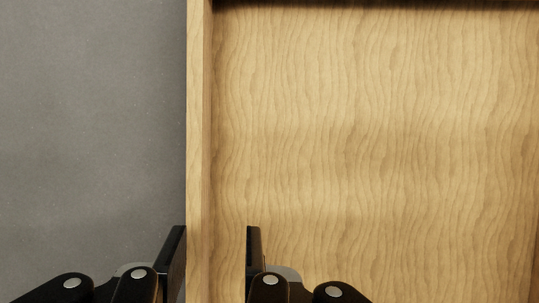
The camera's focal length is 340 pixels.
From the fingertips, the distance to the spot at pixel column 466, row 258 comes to 16.1 cm.
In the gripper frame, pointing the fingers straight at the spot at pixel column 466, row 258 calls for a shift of 14.7 cm right and 3.4 cm down.
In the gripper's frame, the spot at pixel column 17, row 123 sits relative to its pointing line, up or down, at 4.6 cm up.
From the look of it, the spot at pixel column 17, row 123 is 21.6 cm from the camera.
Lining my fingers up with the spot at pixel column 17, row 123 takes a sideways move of 13.1 cm left.
